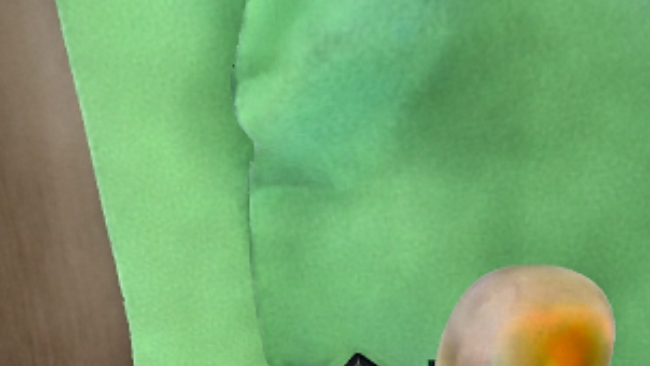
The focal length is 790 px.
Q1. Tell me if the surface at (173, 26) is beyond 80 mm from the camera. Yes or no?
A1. yes

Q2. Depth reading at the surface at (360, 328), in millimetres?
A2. around 213 mm

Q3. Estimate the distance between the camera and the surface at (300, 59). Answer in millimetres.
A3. around 165 mm

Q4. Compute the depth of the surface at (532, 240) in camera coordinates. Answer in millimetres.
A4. around 199 mm

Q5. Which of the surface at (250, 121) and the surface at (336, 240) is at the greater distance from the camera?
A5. the surface at (336, 240)

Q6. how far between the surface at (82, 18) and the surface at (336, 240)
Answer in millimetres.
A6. around 83 mm

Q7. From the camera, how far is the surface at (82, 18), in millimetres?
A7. around 190 mm

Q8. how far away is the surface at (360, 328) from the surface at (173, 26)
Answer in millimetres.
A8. around 92 mm

